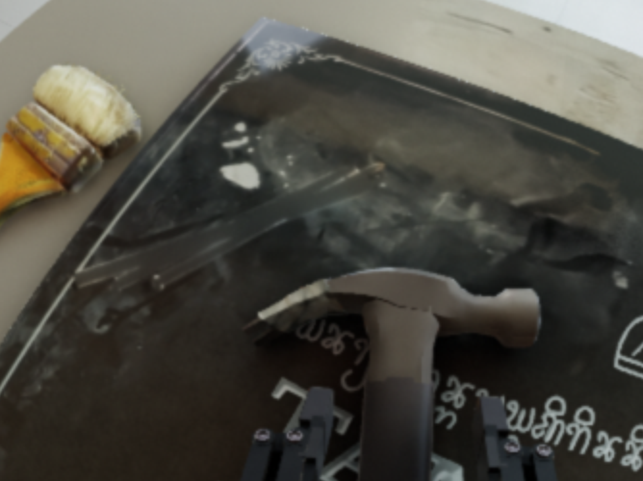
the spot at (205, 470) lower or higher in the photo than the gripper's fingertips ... Lower.
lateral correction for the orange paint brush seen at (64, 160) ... Left.
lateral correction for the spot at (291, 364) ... Left.
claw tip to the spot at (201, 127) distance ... 20.3cm.
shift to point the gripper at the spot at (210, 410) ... 8.5cm to the left / 2.7cm down.
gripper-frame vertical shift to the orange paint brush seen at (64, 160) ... 6.0cm up.
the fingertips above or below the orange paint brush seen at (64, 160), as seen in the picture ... Below.
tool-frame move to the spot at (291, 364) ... 5.0cm to the left / 1.1cm down / 3.9cm forward.
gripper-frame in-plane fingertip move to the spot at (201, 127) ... 12.6cm to the left / 7.7cm up.
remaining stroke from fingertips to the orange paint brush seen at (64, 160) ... 12.4cm.
